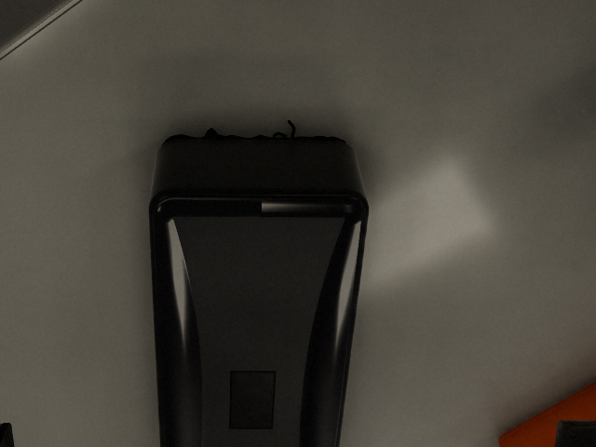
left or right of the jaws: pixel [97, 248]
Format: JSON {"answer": "left"}
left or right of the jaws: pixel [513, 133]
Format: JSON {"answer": "right"}
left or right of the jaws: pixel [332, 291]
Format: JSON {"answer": "right"}
